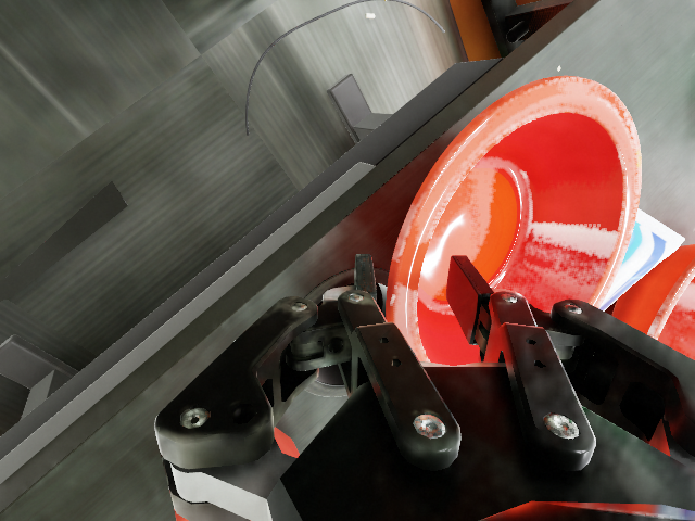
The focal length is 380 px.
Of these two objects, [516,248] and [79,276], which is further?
[79,276]

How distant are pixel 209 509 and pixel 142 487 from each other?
14.6 centimetres

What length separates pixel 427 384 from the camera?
0.08m

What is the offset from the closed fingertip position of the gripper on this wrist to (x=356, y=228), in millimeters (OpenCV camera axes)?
(-23, -23, 26)

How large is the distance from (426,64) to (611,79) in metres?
0.84

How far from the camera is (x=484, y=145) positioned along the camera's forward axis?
0.15 m

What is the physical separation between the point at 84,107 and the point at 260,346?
32.00 inches

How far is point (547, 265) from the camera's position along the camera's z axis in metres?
0.25

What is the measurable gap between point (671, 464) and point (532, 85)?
0.14 m

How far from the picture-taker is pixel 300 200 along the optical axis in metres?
0.27

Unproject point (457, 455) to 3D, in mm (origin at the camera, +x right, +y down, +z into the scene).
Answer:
(21, 38, 74)

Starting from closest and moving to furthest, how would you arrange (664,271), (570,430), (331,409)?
(570,430)
(331,409)
(664,271)

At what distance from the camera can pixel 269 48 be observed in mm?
803

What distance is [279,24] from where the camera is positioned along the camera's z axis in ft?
2.63

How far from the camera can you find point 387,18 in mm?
902

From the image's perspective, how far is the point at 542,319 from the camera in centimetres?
12.5

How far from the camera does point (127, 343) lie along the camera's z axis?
24.8 centimetres

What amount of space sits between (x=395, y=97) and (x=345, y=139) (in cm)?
17.4

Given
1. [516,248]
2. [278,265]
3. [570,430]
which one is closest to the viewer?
[570,430]

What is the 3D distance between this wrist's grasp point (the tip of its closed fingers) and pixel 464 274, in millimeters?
29

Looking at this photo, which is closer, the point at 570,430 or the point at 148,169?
the point at 570,430

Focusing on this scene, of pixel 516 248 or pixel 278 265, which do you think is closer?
pixel 278 265

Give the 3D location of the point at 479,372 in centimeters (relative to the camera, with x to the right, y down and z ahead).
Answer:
(3.4, 2.9, 9.7)

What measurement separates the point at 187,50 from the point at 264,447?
2.793 ft

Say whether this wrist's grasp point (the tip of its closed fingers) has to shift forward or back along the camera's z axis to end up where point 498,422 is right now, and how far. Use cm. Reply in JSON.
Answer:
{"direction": "back", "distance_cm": 9.1}

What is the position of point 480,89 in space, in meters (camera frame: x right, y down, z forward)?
(0.075, -0.097, 0.217)

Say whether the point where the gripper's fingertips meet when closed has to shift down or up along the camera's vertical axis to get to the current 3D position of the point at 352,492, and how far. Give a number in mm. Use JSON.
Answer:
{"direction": "down", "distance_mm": 35}
